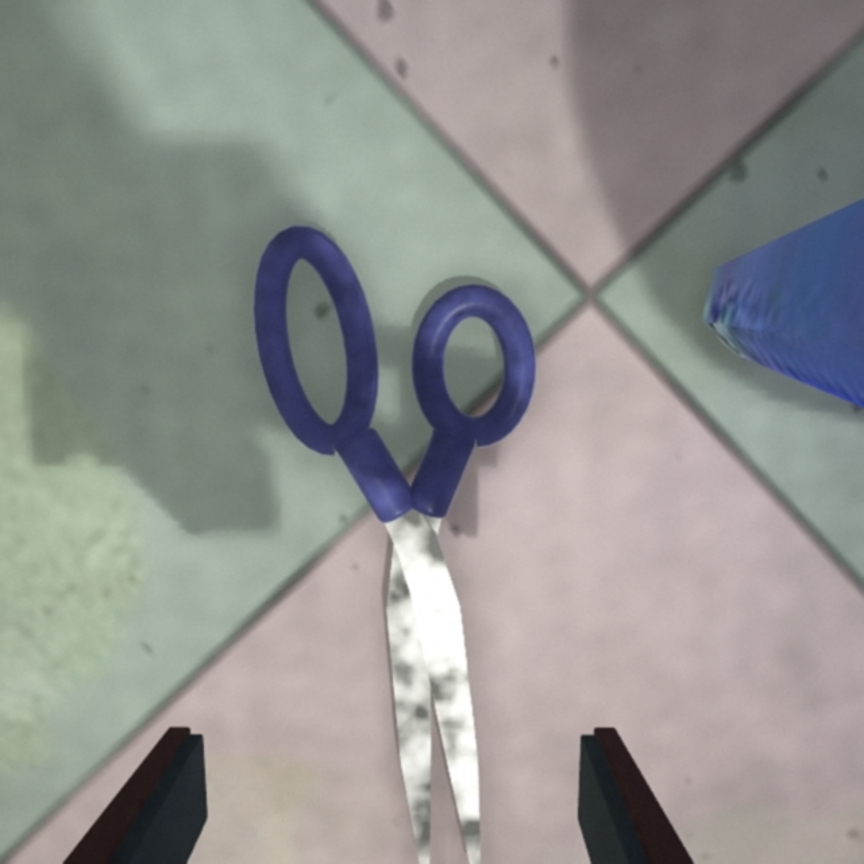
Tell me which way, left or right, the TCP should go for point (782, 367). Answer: I'm going with right.
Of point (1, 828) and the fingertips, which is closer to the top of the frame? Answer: The fingertips are nearer the top of the frame than point (1, 828).
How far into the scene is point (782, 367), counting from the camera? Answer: The camera is 171 mm from point (782, 367).
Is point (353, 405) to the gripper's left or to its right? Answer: Left, judging by the image.
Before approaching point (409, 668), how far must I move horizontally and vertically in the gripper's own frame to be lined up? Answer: In the end effector's frame, pointing the fingers straight at point (409, 668) calls for a shift of 1 mm to the right and 17 mm down.
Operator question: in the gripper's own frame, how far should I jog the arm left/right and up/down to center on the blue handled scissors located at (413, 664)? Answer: Move the gripper 2 mm to the right and 16 mm down.
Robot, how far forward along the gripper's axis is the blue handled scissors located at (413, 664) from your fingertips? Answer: 63 mm.
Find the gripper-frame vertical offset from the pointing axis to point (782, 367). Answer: 81 mm up.
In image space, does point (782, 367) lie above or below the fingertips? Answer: In the frame, point (782, 367) is above the fingertips.
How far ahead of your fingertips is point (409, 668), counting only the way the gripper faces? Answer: Around 63 mm to go.
